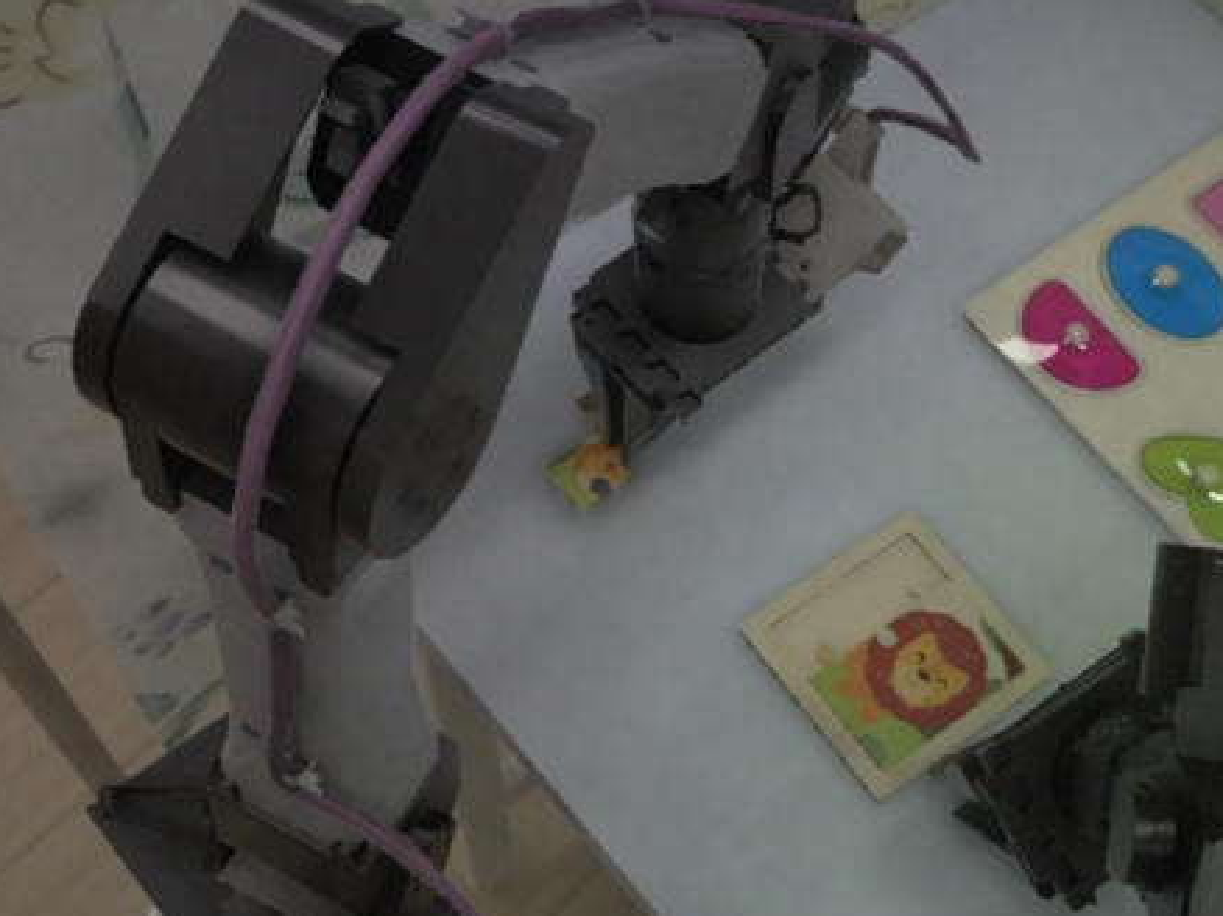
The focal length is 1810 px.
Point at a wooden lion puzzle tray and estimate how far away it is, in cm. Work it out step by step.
Location: (855, 610)
Edges: (826, 566), (965, 739)
Size in pixels = √((965 - 826)² + (739 - 566)²) = 222 px
True size ≈ 10.9 cm
Depth = focal length × true size / size in pixels = 1810 × 10.9 / 222 = 88.9 cm
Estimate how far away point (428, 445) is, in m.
0.466
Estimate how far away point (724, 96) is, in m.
0.614
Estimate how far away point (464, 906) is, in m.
0.635
